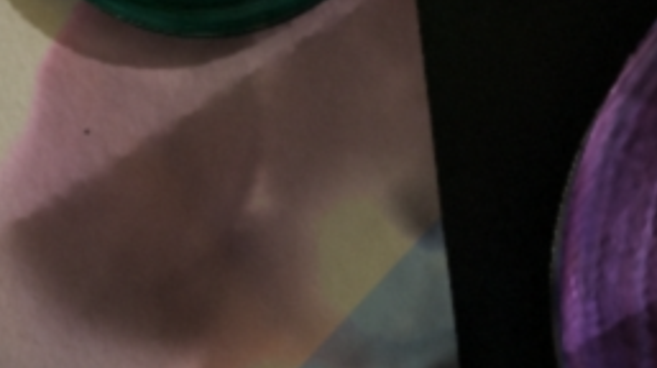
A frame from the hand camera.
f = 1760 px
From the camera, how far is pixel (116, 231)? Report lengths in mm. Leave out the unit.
374
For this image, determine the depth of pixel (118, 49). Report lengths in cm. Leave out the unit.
37.7
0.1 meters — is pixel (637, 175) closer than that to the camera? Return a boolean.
False
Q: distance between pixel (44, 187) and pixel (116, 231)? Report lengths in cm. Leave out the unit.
1.8
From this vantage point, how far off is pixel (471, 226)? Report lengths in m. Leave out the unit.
0.368
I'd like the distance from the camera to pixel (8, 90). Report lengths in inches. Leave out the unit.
14.9
